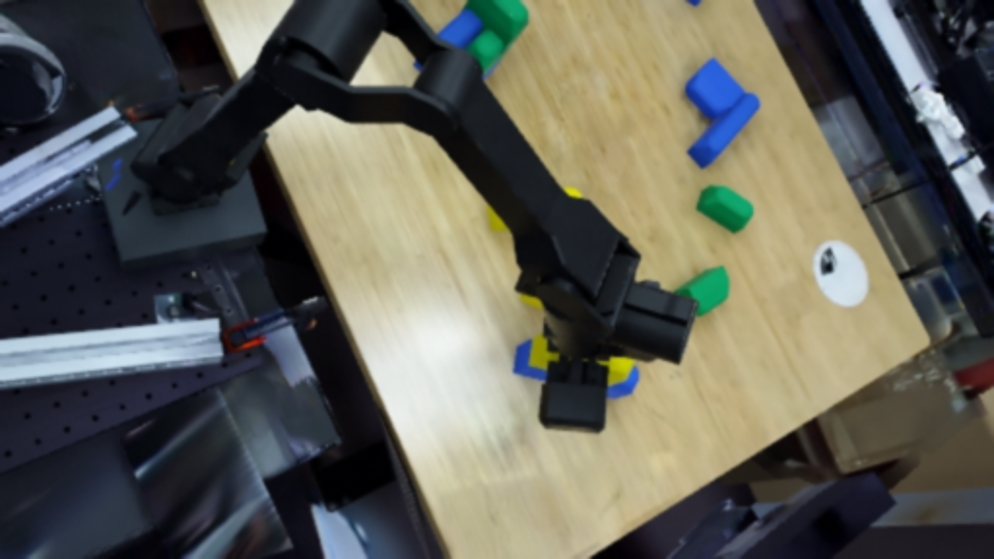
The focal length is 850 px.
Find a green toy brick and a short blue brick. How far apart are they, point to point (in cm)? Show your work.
Green toy brick: pixel (732, 204), depth: about 106.6 cm
Short blue brick: pixel (709, 99), depth: about 111.6 cm
Offset in the image plane: about 14.4 cm
Depth offset = 111.6 - 106.6 = 5.0 cm
Total distance = sqrt(offset in the image plane^2 + depth offset^2) = sqrt(14.4^2 + 5.0^2) = 15.2 cm
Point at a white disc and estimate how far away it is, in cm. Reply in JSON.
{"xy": [841, 290], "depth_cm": 114.5}
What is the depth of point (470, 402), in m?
0.901
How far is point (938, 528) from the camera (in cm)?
207.5
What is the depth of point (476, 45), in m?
0.920
